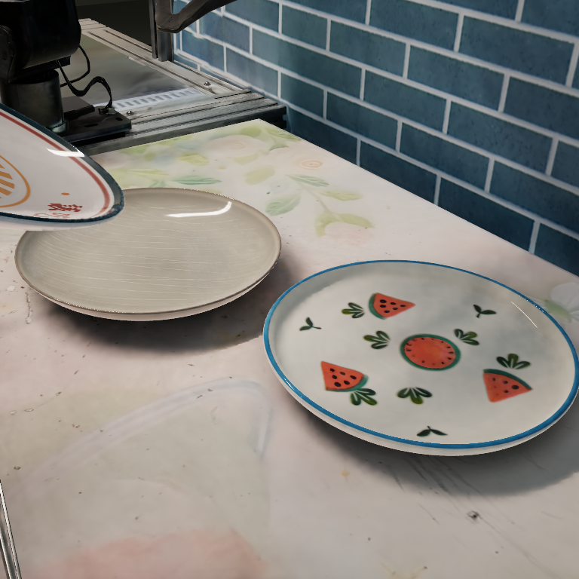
Please tell me the depth of the white plate at (461, 392) as seen from the camera. I need it in cm. Just the number.

46.9

What depth does the camera see the plain beige plate at (139, 262) at? I need it in cm. Just the number.

59.2

For this image, determine the depth of the spot at pixel (219, 421). I need it in cm. Just the number.

45.0

What distance separates the spot at pixel (351, 261) from the camera? I need it in cm. Just the number.

62.3

How much distance separates the camera from the spot at pixel (26, 446)? I need it in cm. Just the number.

42.6

Does the spot at pixel (64, 96) or the spot at pixel (519, 46) sit farther from the camera?

spot at pixel (64, 96)

